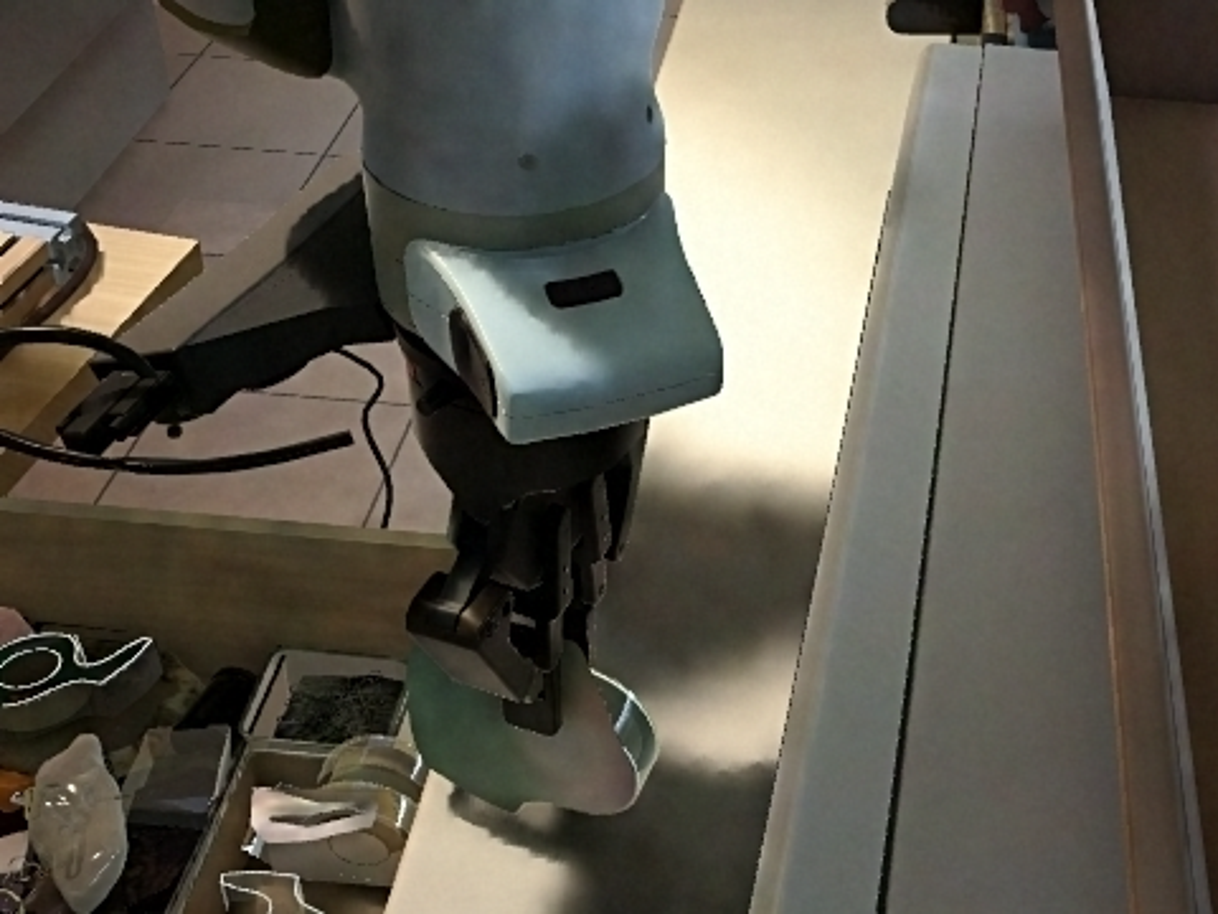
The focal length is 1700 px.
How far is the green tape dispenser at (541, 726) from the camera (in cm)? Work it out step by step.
Physical size ≈ 9.7 cm
Opposite edges: (411, 726), (657, 726)
Size in pixels = 657 - 411 = 246 px
Distance from the camera = focal length · physical size / size in pixels = 1700 · 9.7 / 246 = 67.0 cm
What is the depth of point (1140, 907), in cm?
22.0
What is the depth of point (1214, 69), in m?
0.490
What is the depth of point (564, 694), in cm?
61.5
